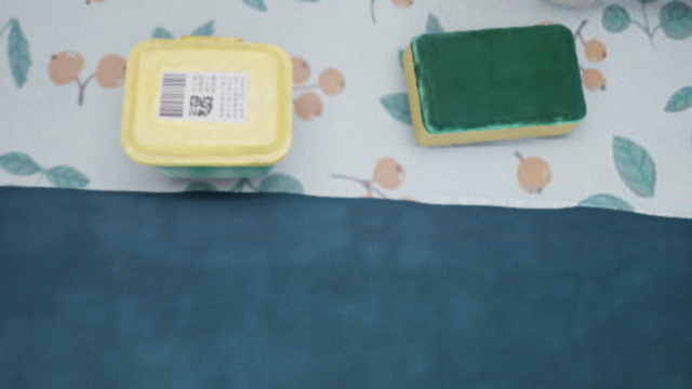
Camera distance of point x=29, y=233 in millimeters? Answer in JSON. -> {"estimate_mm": 421}
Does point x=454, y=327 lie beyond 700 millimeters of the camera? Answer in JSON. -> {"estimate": false}
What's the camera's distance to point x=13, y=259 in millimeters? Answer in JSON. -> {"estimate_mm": 416}
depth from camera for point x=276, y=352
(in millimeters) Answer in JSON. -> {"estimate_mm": 418}
